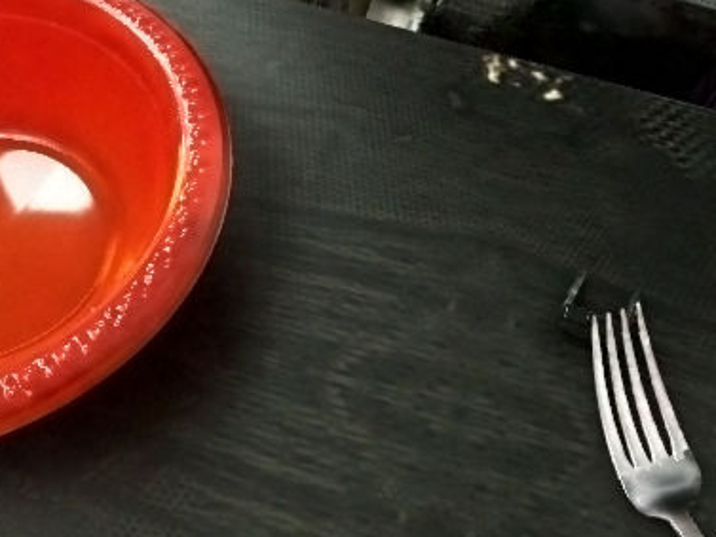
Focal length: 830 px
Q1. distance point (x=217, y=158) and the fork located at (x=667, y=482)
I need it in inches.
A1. 6.9 inches.

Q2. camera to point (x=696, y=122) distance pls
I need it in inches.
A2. 13.5 inches.

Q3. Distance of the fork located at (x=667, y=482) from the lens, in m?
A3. 0.270 meters.

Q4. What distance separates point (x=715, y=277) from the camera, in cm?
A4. 30.9 centimeters.

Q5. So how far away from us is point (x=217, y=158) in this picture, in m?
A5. 0.254 meters.

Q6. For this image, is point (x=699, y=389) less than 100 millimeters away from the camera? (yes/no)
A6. No.

